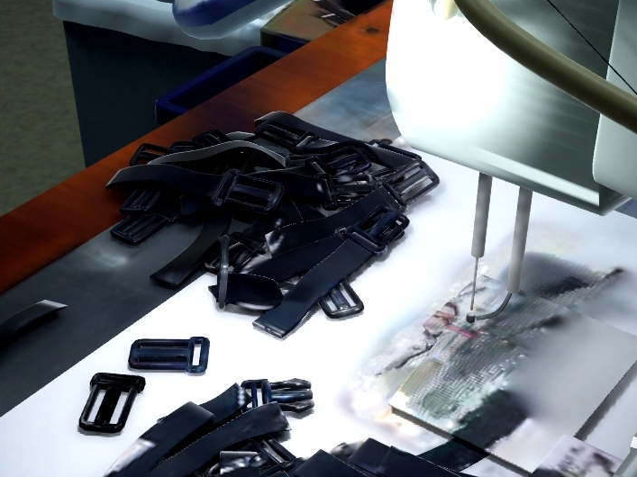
[request] Which object, pixel (606, 122) or the dark plastic buckle at pixel (177, 353), has more distance to the camera?
[reply] dark plastic buckle at pixel (177, 353)
[request] Give me the depth of pixel (281, 418). Answer in cm.
[reply] 60.8
[request] Tell me the distance from the viewpoint to the dark strap at pixel (269, 420). Answer in cm.
[reply] 60.4
[request] Is the camera more than 51 cm away from pixel (414, 242)?
[reply] yes
[request] Distance of pixel (462, 458) from the lens (cm)?
[reply] 59.3
[request] Range to pixel (328, 439) (cm)?
[reply] 60.5
